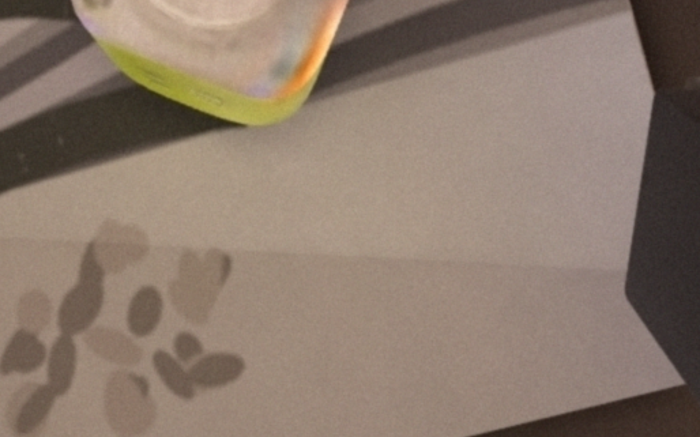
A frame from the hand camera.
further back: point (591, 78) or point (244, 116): Point (591, 78).
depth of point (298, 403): 11 in.
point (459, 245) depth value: 11 in.
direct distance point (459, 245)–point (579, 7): 3 in.
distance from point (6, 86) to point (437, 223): 5 in.
